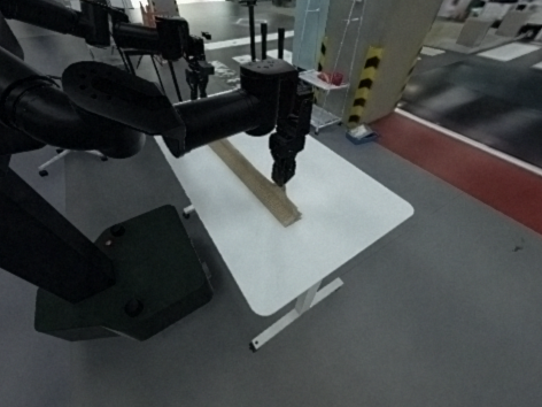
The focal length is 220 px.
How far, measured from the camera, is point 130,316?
0.901 meters

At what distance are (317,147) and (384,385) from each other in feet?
3.705

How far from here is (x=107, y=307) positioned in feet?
3.053

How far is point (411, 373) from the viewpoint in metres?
1.080

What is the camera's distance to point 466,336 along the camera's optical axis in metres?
1.194

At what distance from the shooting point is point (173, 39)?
750mm

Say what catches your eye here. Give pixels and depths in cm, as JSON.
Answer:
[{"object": "long tan towel", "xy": [276, 199], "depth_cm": 71.0}]

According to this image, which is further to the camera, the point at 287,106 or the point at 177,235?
the point at 177,235

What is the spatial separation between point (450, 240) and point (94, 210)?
8.770ft

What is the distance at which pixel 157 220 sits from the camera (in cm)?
124.7

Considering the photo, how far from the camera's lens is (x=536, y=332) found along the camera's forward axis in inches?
47.93

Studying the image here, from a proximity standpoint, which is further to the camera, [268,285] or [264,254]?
[264,254]

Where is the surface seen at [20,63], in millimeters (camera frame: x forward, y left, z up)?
(263, 316, 176)

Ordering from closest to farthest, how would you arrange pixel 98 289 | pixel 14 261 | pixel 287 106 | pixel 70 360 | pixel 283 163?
1. pixel 287 106
2. pixel 283 163
3. pixel 14 261
4. pixel 98 289
5. pixel 70 360

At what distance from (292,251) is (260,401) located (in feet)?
2.784

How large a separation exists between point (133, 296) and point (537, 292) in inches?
87.66

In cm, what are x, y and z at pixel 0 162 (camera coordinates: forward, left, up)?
(52.3, 67.7, 10.4)

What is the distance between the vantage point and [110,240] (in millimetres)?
1150
